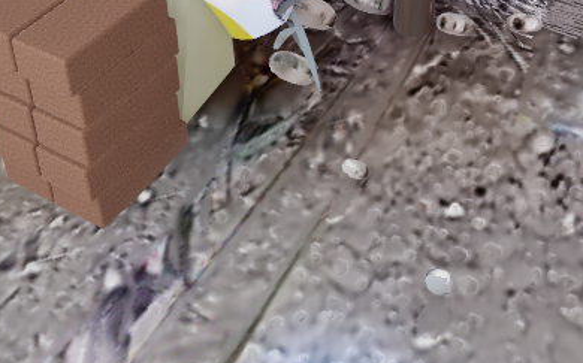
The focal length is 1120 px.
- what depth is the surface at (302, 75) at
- 1.91 m
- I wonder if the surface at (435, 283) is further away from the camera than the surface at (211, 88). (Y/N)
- N
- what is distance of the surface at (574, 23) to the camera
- 1.96 m
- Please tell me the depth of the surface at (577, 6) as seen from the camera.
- 2.00 m
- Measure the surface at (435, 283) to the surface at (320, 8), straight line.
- 0.57 m
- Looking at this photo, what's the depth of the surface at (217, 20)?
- 1.89 m
